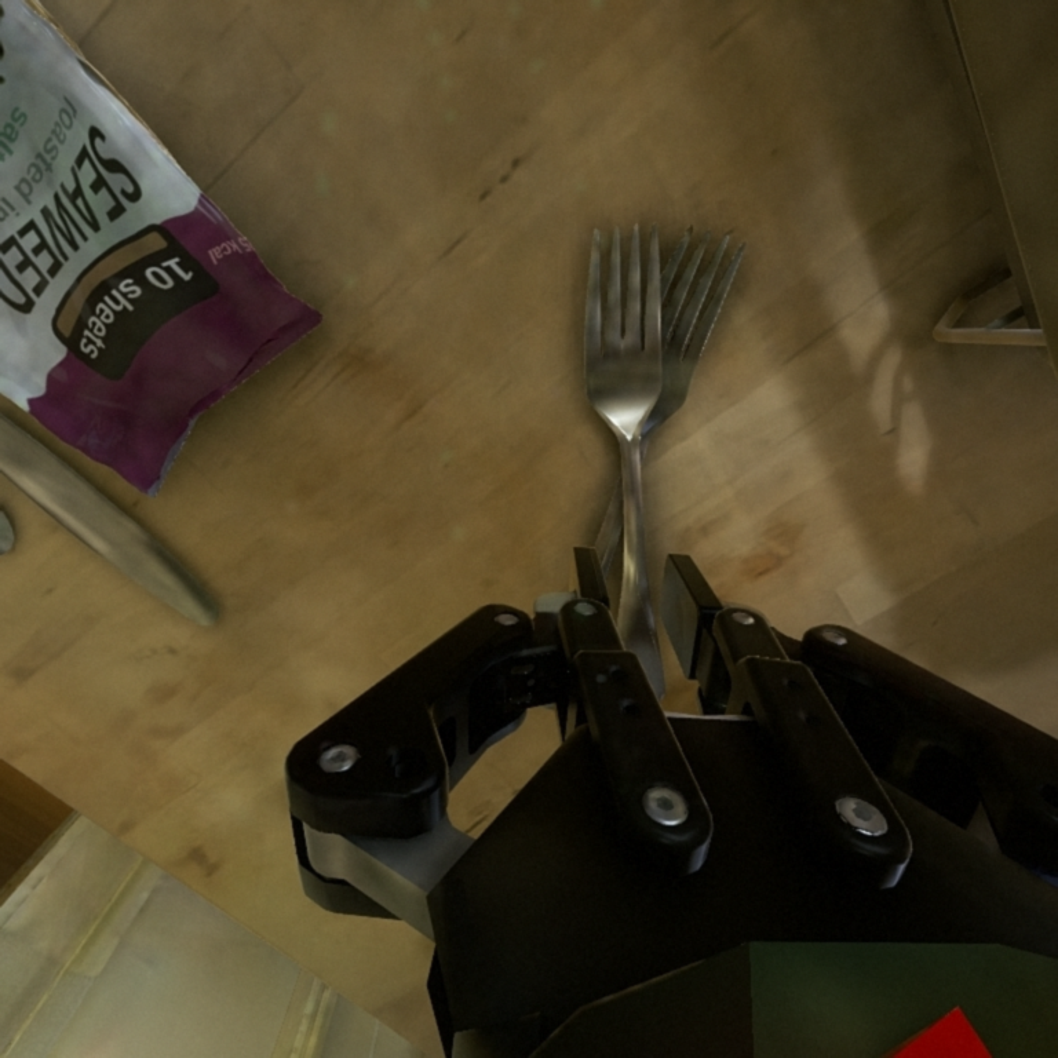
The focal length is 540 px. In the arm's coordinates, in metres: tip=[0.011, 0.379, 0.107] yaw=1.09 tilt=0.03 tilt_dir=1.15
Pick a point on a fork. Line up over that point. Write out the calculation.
Fork: at (608, 387)
Where the gripper would land: (609, 532)
Gap right in the picture ~ -0.005 m
Gap up in the picture ~ 0.054 m
Picture right, in the arm's axes = (cos(yaw), sin(yaw)) = (cos(1.09), sin(1.09)) = (0.462, 0.887)
Picture up, in the arm's axes = (-sin(yaw), cos(yaw)) = (-0.887, 0.462)
Move = gap right * picture right + gap up * picture up = -0.005 * (0.462, 0.887) + 0.054 * (-0.887, 0.462) = (-0.050, 0.021) m
Target = tip + move = (0.011, 0.379) + (-0.050, 0.021) = (-0.039, 0.400) m
Length of the move = sqrt((-0.050)**2 + 0.021**2) = 0.054 m
Lined up to begin with (within 0.02 m)? 0.054 >= 0.02, so no
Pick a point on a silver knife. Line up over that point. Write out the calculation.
Silver knife: at (91, 506)
Where the gripper would land: (609, 532)
Gap right in the picture ~ -0.199 m
Gap up in the picture ~ -0.002 m
Picture right, in the arm's axes = (cos(yaw), sin(yaw)) = (cos(1.09), sin(1.09)) = (0.462, 0.887)
Picture up, in the arm's axes = (-sin(yaw), cos(yaw)) = (-0.887, 0.462)
Move = gap right * picture right + gap up * picture up = -0.199 * (0.462, 0.887) + (-0.002) * (-0.887, 0.462) = (-0.090, -0.177) m
Target = tip + move = (0.011, 0.379) + (-0.090, -0.177) = (-0.079, 0.202) m
Length of the move = sqrt((-0.090)**2 + (-0.177)**2) = 0.199 m
Lined up to begin with (within 0.02 m)? 0.199 >= 0.02, so no
